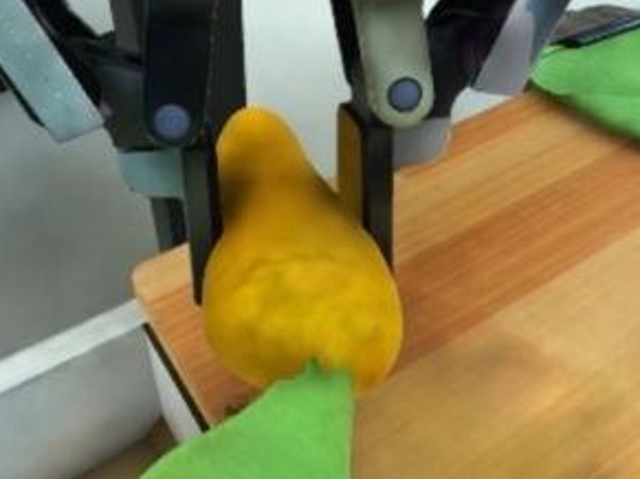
How far back from the lens is the spot at pixel <152, 80>?
A: 115 mm
B: 53 mm
Answer: A
Straight-line distance, the spot at pixel <29, 209> to the spot at pixel <152, 80>?
A: 498 mm
B: 246 mm
C: 1010 mm
D: 121 mm
Answer: C
is the spot at pixel <29, 209> closer than 780 mm to the camera
A: Yes
B: No
Answer: B
How distant is the spot at pixel <555, 464> from the spot at pixel <533, 163>?
A: 66 mm
B: 119 mm
C: 214 mm
Answer: B
